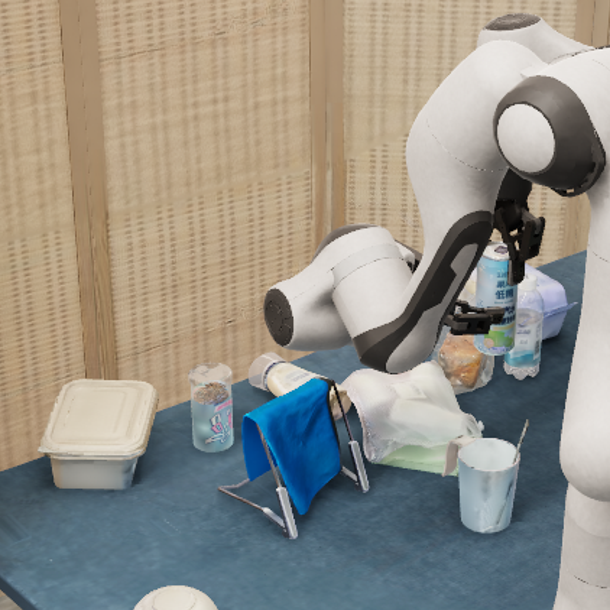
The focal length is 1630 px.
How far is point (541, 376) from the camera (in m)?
2.506
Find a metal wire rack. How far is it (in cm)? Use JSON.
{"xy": [286, 513], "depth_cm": 209.4}
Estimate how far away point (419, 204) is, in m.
1.740
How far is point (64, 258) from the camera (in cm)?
292.9
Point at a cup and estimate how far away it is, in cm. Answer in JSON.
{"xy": [487, 493], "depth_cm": 209.6}
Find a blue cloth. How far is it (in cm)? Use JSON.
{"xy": [308, 461], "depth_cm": 216.0}
